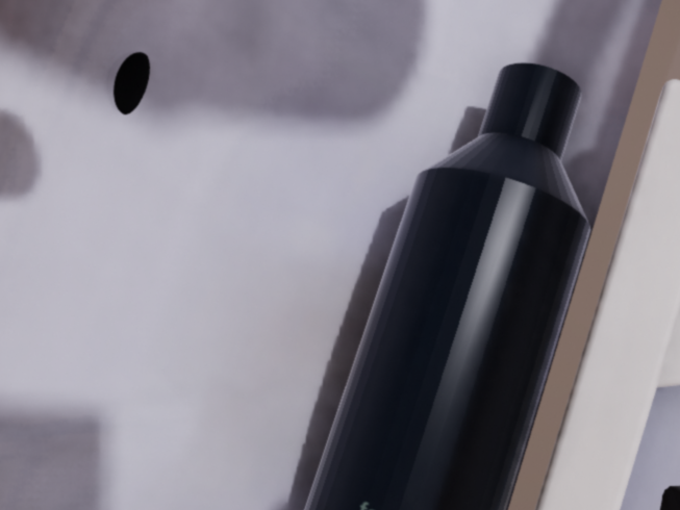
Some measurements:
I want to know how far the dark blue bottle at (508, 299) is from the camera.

Approx. 8.5 in

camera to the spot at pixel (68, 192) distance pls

Approx. 8.4 in

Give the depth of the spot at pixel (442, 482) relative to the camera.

Approx. 8.1 in

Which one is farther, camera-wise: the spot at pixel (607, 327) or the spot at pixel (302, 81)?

The spot at pixel (302, 81)

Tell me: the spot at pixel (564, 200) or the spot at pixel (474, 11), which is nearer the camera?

The spot at pixel (564, 200)

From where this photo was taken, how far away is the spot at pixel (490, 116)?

Approx. 9.7 in

